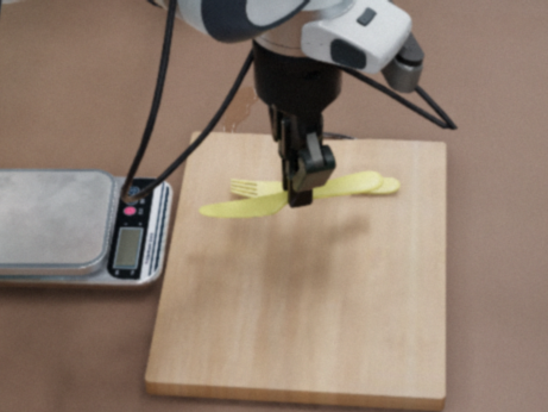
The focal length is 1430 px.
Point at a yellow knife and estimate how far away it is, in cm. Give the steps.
Position in the image: (251, 204)
Opposite edges: (206, 215), (287, 201)
Span in pixels = sqrt((287 - 206)^2 + (215 - 201)^2) = 82 px
Real span: about 7.5 cm
Depth = focal length * real span / span in pixels = 1430 * 7.5 / 82 = 130.8 cm
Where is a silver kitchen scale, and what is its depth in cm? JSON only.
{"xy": [31, 236], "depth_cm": 133.1}
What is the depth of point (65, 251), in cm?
131.5
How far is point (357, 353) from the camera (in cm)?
124.1
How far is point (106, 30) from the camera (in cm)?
160.8
